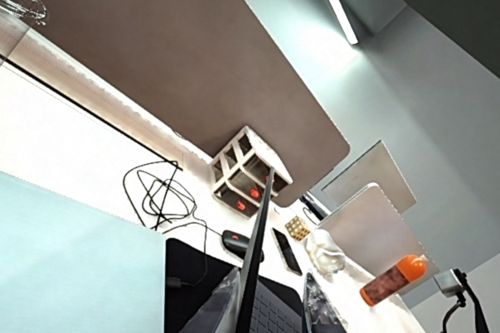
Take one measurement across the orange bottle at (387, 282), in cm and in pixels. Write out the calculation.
Physical size ≈ 29.9 cm
Edge pixels: (362, 298), (426, 258)
Apparent size = √((426 - 362)² + (298 - 258)²) = 75 px
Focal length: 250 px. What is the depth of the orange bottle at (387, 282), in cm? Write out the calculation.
Distance = focal length · physical size / apparent size = 250 · 29.9 / 75 = 99.7 cm
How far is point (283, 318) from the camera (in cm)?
45.1
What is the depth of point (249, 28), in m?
0.55
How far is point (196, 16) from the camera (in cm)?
50.9
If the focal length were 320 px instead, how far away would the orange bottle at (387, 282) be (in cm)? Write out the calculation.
Distance = focal length · physical size / apparent size = 320 · 29.9 / 75 = 127.6 cm
